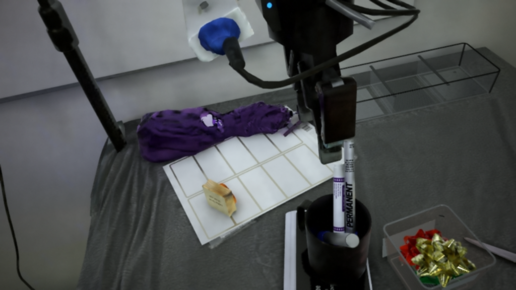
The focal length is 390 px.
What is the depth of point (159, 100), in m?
0.90
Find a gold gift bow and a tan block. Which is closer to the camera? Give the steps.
Gold gift bow: at (445, 256), depth ≈ 46.2 cm
Tan block: at (223, 198), depth ≈ 63.2 cm
Compare the depths: 46.2 < 63.2
Answer: gold gift bow
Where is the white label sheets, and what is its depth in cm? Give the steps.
Pixel: (271, 160)
Edge pixels: (182, 205), (310, 141)
Size in pixels = √((310 - 182)² + (205 - 141)²) = 143 px
Physical size ≈ 27.7 cm
Depth = focal length × physical size / size in pixels = 390 × 27.7 / 143 = 75.5 cm
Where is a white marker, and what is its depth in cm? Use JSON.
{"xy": [340, 195], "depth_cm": 50.5}
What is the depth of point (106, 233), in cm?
66.2
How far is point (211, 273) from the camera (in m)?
0.59
